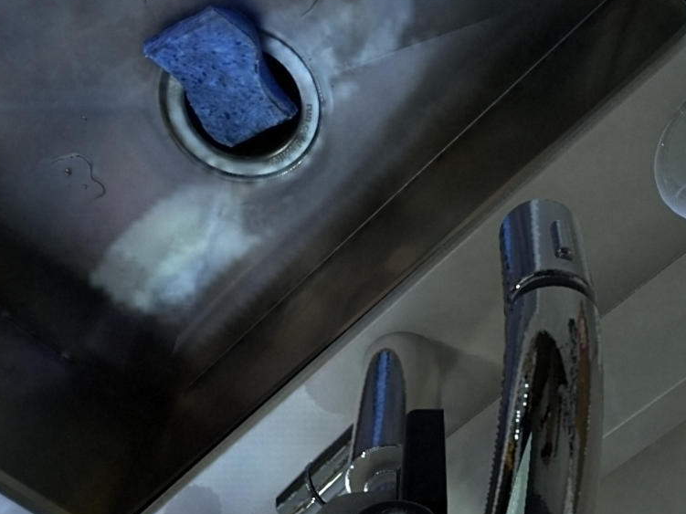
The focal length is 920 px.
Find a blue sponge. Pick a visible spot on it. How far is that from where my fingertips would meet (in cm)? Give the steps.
Where the fingertips would meet: pixel (588, 453), depth ≈ 16.7 cm
Blue sponge: pixel (203, 60), depth ≈ 65.3 cm
Forward = object depth − fingertip depth = 65.3 − 16.7 = 48.6 cm
Right of the fingertips ≈ -19.0 cm
Down from the fingertips ≈ -19.1 cm
Total distance = √(forward² + right² + down²) = √(48.6² + (-19.0)² + (-19.1)²) = 55.6 cm
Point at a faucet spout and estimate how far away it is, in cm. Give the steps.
Pixel: (535, 426)
Opposite edges: (498, 418), (602, 426)
Size in the image = √((602 − 498)² + (426 − 418)²) = 104 px
True size ≈ 2.7 cm
Distance from the camera = focal length × true size ÷ size in the image = 920 × 2.7 ÷ 104 = 23.9 cm
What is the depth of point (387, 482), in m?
0.489
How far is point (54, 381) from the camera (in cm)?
76.5
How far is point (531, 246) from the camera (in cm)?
28.0
